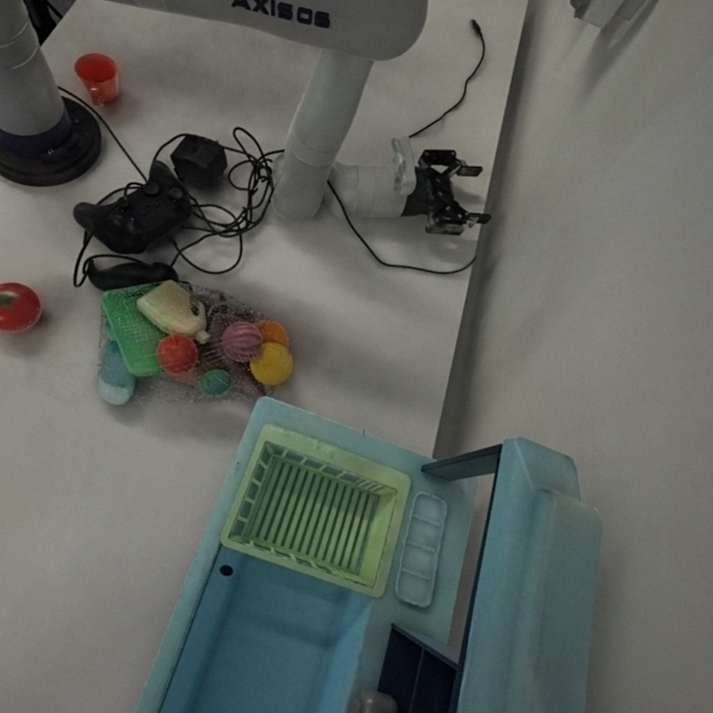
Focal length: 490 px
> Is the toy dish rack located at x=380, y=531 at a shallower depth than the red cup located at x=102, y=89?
yep
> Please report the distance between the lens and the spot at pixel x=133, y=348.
572 mm
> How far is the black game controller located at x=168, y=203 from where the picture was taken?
669 mm
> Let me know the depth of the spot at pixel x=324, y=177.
680 mm
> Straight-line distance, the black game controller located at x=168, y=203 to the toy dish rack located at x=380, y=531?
510 mm
